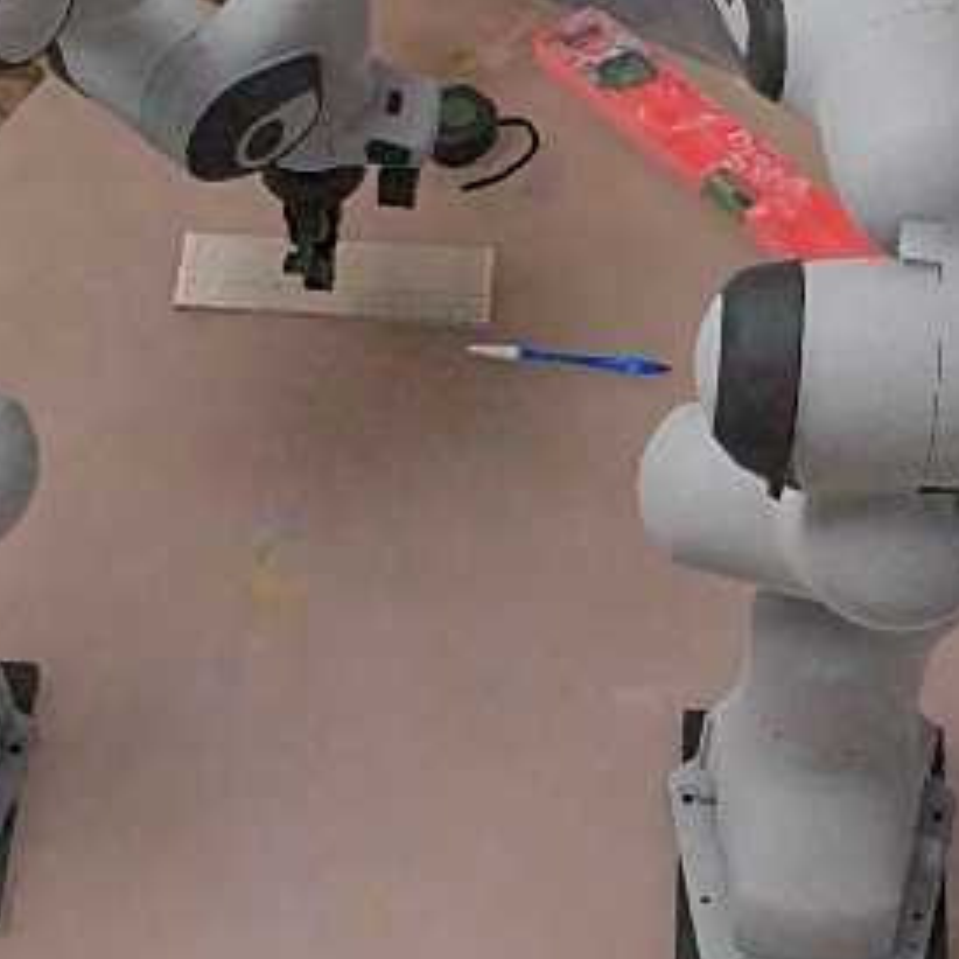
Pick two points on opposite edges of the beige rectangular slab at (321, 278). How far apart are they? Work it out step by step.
Physical size ≈ 23.3 cm
Opposite edges: (178, 271), (489, 288)
Size in pixels = √((489 - 178)² + (288 - 271)²) = 311 px
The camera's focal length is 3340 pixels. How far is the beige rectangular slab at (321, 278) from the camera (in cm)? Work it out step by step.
Distance from the camera = focal length × physical size / size in pixels = 3340 × 23.3 / 311 = 250.2 cm
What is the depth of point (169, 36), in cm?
215.2
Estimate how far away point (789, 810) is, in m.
2.079
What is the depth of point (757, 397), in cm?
158.0
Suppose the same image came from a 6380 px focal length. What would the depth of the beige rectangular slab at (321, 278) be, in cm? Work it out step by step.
Distance from the camera = focal length × physical size / size in pixels = 6380 × 23.3 / 311 = 478.0 cm
